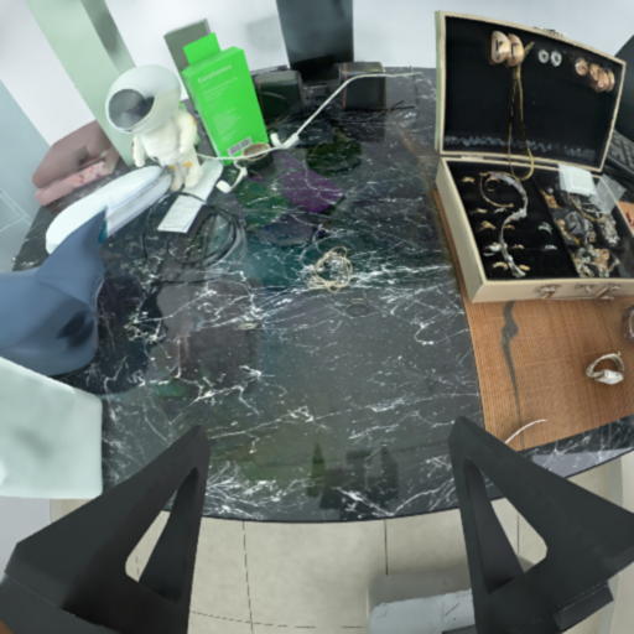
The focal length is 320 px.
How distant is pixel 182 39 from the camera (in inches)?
15.76

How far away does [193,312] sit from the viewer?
333 mm

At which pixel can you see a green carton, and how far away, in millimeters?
(242, 117), 375 millimeters

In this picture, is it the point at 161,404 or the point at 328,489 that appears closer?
the point at 328,489

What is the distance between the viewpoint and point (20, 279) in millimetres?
255

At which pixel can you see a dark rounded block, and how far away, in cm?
[277,84], 40.2 cm

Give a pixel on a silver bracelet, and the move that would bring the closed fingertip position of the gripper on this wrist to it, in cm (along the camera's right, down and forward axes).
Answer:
(514, 216), offset (21.1, -15.2, 18.6)

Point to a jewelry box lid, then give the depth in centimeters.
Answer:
(559, 91), 24.5 centimeters

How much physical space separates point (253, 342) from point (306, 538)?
853mm

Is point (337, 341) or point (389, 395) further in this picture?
point (337, 341)

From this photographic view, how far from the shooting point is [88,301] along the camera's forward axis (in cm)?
27.4

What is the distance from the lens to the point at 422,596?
543 mm

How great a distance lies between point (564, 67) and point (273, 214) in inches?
16.80

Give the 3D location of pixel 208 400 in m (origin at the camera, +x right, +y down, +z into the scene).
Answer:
(-0.105, 0.081, 0.292)

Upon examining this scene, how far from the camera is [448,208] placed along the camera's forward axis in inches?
13.04

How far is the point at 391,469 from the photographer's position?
0.249m

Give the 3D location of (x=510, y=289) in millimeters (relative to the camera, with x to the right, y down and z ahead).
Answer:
(185, -27, 267)

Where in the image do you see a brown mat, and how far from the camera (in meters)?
(515, 379), 0.262 meters

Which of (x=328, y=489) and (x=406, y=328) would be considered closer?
(x=328, y=489)

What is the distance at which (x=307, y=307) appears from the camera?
319mm

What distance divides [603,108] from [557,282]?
0.958 feet

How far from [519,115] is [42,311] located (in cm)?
58.6
